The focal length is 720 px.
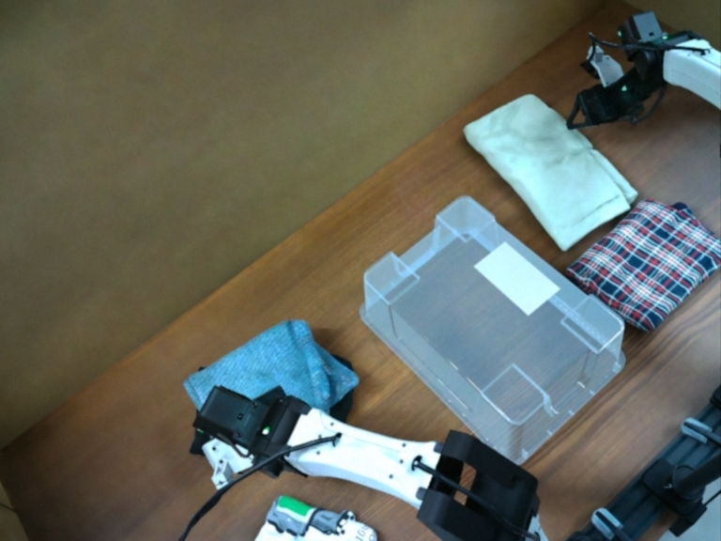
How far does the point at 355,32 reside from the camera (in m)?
1.170

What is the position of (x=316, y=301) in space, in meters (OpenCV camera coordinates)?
(-0.081, 0.058, 1.327)

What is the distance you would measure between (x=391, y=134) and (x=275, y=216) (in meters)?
0.287

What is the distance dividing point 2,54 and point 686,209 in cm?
110.8

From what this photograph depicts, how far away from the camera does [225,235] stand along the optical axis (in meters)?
1.286

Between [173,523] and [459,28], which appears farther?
[459,28]

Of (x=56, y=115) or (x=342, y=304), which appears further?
(x=342, y=304)

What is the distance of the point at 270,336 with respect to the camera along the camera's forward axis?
1.200 meters

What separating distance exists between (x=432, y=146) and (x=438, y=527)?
976 mm

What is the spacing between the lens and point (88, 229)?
107.5 centimetres

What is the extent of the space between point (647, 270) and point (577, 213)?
16.2cm

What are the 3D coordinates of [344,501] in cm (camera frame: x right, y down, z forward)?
(-2.6, 36.4, 113.2)

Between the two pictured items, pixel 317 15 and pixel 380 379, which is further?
pixel 380 379

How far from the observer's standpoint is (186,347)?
1.312 metres

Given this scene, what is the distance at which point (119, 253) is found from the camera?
1.146 metres

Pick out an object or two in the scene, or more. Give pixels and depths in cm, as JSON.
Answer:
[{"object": "clear plastic container", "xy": [529, 377], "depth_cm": 106.3}, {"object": "pale green folded cloth", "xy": [517, 152], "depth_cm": 140.1}]

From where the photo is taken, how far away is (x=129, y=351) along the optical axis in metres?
1.316

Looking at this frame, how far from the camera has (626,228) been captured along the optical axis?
126.9 centimetres
